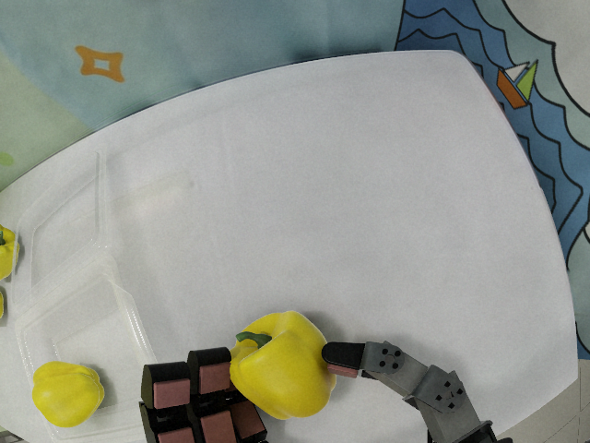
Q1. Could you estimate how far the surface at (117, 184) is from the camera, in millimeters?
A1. 296 mm

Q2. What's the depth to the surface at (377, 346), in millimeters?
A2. 155 mm

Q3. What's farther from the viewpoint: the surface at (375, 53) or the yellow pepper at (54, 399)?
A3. The surface at (375, 53)

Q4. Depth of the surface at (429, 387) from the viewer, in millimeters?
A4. 127 mm

